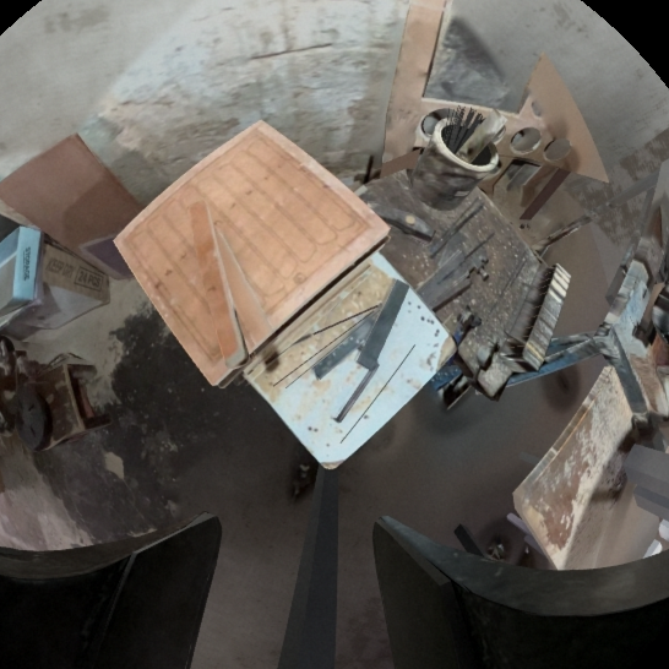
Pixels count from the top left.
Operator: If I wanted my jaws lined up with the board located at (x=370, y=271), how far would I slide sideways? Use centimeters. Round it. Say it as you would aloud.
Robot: right nine centimetres
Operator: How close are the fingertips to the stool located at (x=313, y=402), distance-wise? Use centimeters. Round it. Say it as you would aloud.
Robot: thirty-three centimetres
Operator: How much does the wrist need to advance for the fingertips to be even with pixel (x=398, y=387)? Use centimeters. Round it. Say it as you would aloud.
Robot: thirty centimetres
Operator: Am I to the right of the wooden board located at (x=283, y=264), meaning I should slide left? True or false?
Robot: true
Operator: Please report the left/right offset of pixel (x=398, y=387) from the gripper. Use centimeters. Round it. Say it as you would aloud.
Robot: right thirteen centimetres
